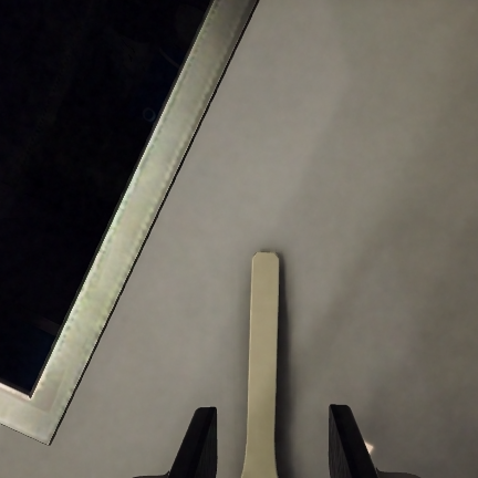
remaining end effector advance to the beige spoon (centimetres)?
approx. 3.1 centimeters
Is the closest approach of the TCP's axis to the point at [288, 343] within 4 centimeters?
yes
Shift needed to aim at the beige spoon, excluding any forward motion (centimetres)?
left: 0.5 centimeters, up: 0.7 centimeters
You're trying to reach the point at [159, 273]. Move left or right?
left
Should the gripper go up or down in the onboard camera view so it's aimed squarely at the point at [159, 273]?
up
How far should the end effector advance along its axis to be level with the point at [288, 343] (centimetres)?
approx. 4.0 centimeters
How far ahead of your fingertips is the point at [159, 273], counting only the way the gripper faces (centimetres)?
approx. 4.0 centimeters
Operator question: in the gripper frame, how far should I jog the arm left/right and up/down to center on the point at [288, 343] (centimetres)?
right: 0.6 centimeters, up: 1.5 centimeters
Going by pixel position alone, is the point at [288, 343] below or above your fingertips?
above
